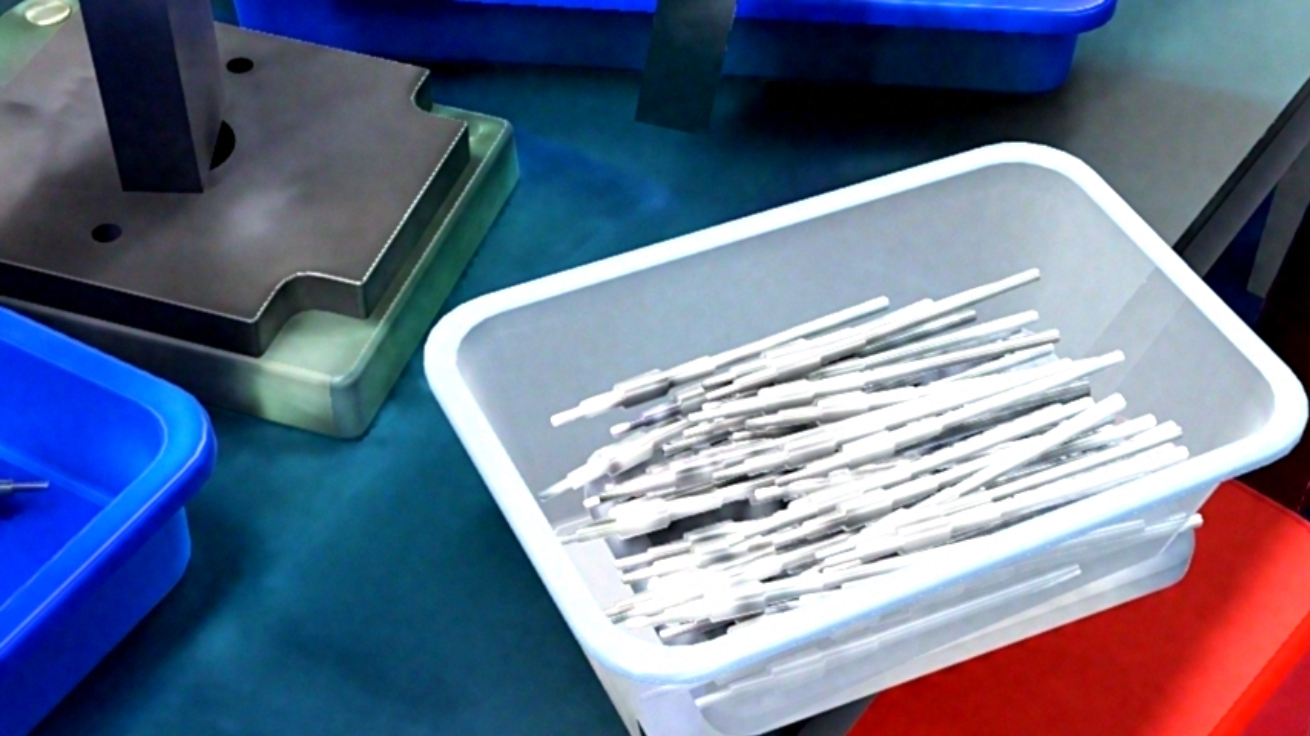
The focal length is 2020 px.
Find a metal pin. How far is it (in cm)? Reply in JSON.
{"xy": [806, 388], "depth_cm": 51.3}
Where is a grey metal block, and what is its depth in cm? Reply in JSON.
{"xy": [155, 45], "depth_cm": 53.1}
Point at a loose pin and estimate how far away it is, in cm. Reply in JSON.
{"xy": [815, 500], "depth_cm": 49.5}
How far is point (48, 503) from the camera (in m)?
0.530
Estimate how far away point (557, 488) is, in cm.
51.7
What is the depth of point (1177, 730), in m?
0.875
